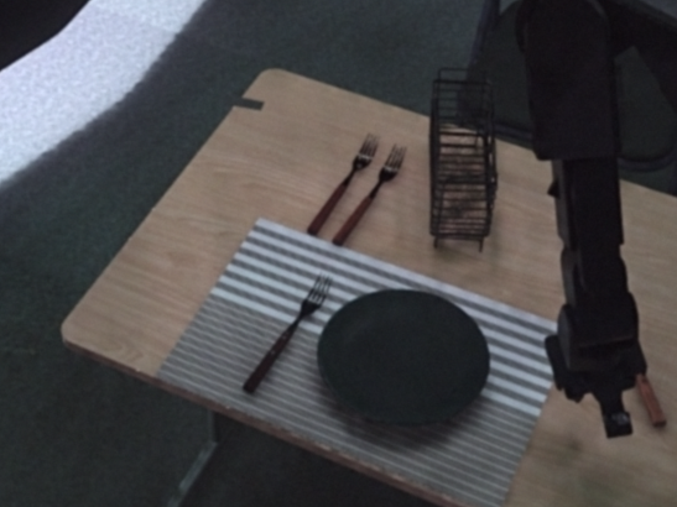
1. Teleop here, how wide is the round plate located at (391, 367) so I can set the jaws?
About 0.21m.
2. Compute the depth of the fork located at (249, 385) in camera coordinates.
About 1.57m.
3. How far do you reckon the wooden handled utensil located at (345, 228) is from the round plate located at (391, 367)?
About 0.24m.
